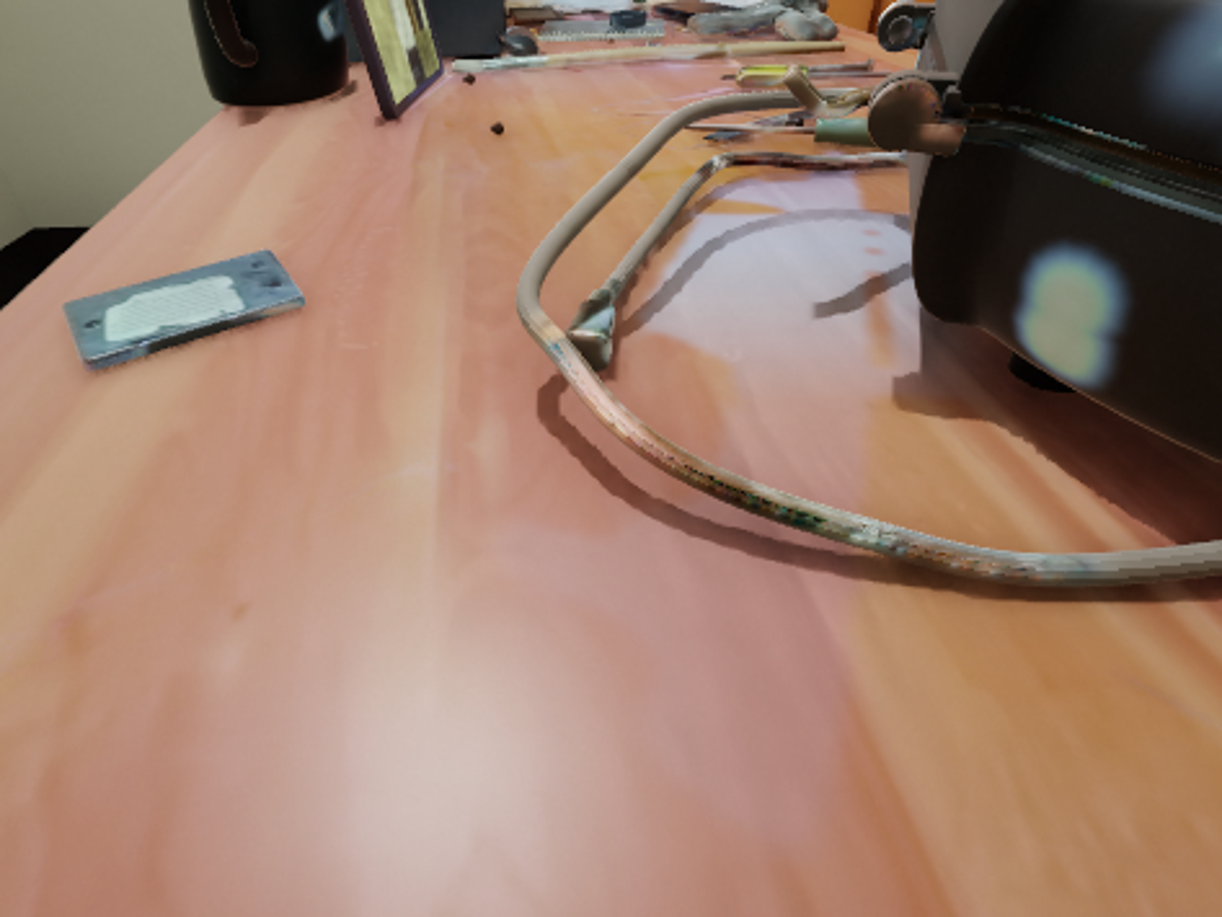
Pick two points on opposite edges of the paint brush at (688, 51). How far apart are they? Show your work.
Actual size ≈ 34.1 cm
Endpoints: (452, 65), (847, 43)
Size in pixels = √((847 − 452)² + (65 − 43)²) = 396 px
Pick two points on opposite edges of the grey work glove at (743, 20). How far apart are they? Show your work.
Actual size ≈ 13.2 cm
Endpoints: (687, 20), (833, 20)
Size in pixels = 833 − 687 = 146 px
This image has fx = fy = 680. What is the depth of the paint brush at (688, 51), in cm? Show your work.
Distance = focal length × actual size / size in pixels = 680 × 34.1 / 396 = 58.6 cm
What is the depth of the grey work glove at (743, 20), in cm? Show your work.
Distance = focal length × actual size / size in pixels = 680 × 13.2 / 146 = 61.5 cm
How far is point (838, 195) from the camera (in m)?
0.340
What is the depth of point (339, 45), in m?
0.537
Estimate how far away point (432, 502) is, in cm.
18.3
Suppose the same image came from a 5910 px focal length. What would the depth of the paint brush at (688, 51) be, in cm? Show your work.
Distance = focal length × actual size / size in pixels = 5910 × 34.1 / 396 = 508.9 cm
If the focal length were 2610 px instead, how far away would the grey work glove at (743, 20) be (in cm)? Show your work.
Distance = focal length × actual size / size in pixels = 2610 × 13.2 / 146 = 236.0 cm
